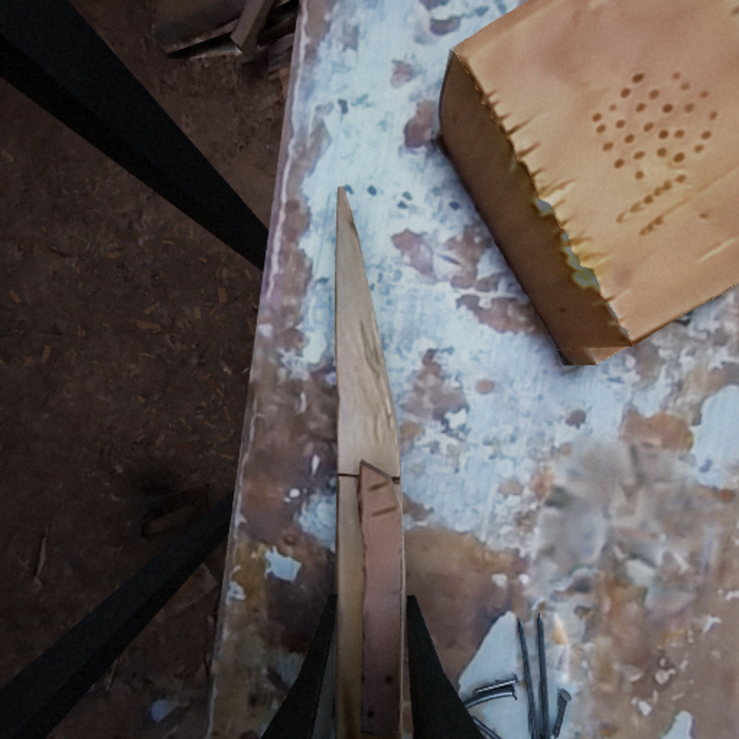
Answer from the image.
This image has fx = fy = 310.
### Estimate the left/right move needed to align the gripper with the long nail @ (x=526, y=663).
right 2.6 inches

